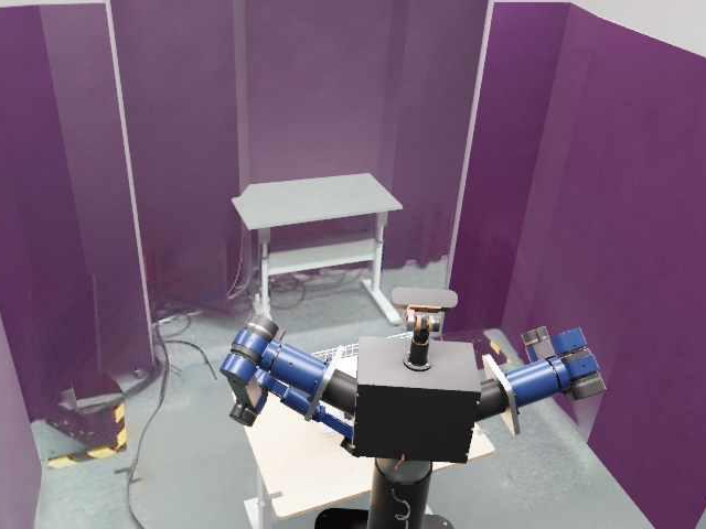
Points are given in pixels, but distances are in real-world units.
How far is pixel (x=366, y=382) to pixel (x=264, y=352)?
It's about 0.29 metres.
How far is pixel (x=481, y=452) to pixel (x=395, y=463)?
It's about 0.71 metres.
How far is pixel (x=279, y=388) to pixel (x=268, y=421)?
It's about 0.50 metres.
